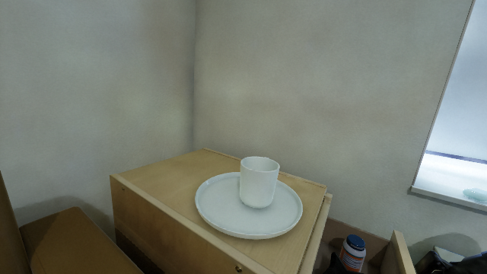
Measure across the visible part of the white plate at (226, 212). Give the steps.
Real span ≈ 25.3 cm
Edges: (194, 195), (300, 217)
Span in the image = √((300 - 194)² + (217 - 195)²) = 108 px
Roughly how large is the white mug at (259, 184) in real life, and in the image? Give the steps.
Real span ≈ 12.5 cm
Edges: (259, 207), (260, 156)
Span in the image = √((260 - 259)² + (207 - 156)²) = 51 px
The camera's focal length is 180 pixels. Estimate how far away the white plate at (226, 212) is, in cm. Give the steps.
Depth = focal length · real span / span in the image = 180 · 25.3 / 108 = 42.2 cm
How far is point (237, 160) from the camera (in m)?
0.733
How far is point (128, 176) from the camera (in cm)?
52.7
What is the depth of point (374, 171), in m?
0.587
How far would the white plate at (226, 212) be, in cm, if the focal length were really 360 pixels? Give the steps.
Depth = focal length · real span / span in the image = 360 · 25.3 / 108 = 84.3 cm
